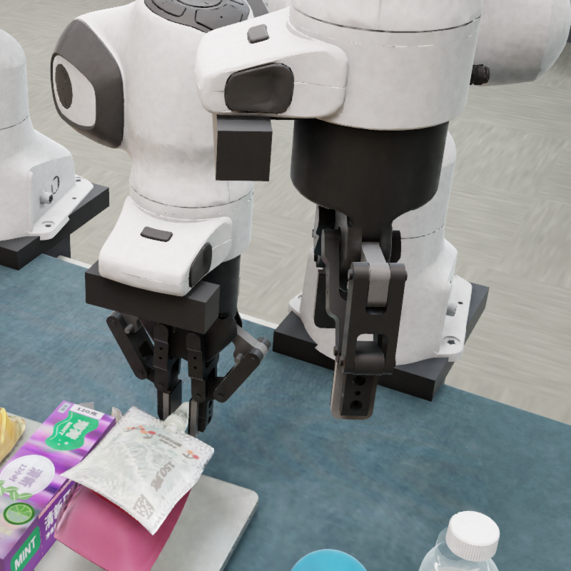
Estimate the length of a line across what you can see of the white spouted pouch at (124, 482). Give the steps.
Real span ~ 8.3 cm
Edge pixels: (83, 460), (180, 514)
Apparent span = sqrt((180 - 83)**2 + (514 - 460)**2) = 111 px
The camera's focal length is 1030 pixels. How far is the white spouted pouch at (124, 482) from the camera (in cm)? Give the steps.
Distance from the camera = focal length * real span / apparent span = 1030 * 8.3 / 111 = 77.0 cm
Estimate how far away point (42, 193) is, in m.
1.255
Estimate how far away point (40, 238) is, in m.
1.243
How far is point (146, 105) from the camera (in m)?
0.666
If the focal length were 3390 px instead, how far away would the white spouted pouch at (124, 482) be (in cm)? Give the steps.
Distance from the camera = focal length * real span / apparent span = 3390 * 8.3 / 111 = 253.5 cm
